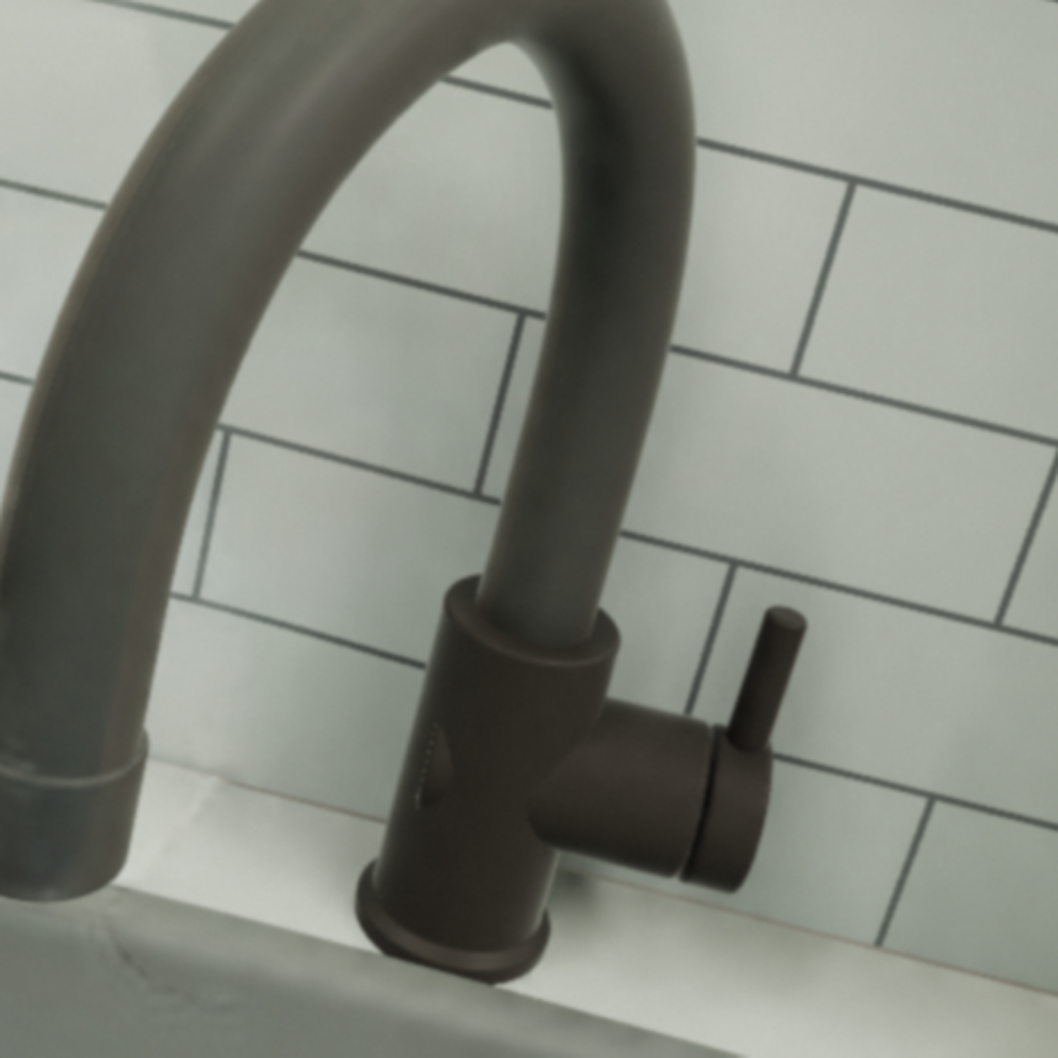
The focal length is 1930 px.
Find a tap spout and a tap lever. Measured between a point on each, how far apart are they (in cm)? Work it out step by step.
Tap spout: at (333, 39), depth ≈ 21.3 cm
Tap lever: at (731, 838), depth ≈ 33.2 cm
Offset in the image plane ≈ 13.1 cm
Depth offset = 33.2 - 21.3 = 11.9 cm
Straight-line distance = √(offset in the image plane² + depth offset²) = √(13.1² + 11.9²) = 17.7 cm
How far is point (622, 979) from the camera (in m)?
0.356
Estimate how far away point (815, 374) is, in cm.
34.5
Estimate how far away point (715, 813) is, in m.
0.332
